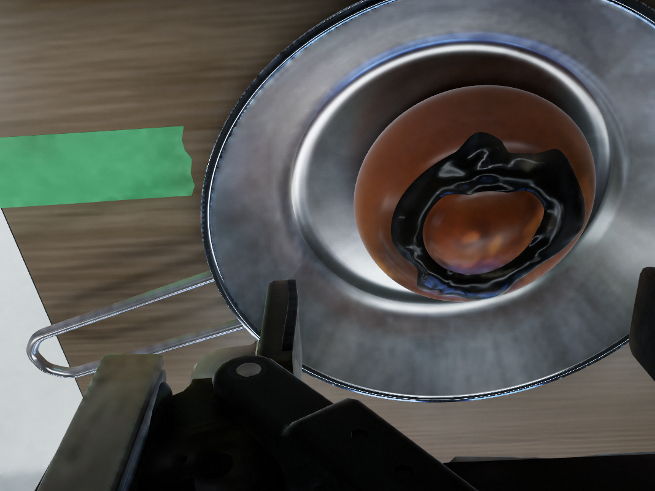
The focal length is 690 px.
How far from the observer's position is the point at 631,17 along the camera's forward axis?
0.493 feet

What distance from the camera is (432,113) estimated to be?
0.17 metres

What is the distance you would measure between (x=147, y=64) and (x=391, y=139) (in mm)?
67

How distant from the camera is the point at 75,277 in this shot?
8.84 inches

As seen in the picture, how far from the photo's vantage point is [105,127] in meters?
0.19

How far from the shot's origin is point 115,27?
0.570 feet

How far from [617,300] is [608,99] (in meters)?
0.06

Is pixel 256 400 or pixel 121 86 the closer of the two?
pixel 256 400

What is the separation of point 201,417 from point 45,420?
4.677ft

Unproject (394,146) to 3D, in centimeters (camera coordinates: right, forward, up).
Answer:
(1.7, 17.2, 2.4)

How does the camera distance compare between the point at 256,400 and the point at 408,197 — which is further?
the point at 408,197

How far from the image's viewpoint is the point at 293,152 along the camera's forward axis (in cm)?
19.3

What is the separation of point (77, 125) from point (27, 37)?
0.086 feet

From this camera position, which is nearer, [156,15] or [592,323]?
[156,15]

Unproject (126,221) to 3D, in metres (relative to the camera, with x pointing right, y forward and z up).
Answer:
(-0.062, 0.211, 0.007)

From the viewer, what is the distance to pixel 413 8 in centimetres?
15.3

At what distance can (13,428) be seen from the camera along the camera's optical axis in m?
1.40

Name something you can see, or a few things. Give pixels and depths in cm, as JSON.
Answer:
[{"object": "orange brown round toy", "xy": [503, 216], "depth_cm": 17.2}]
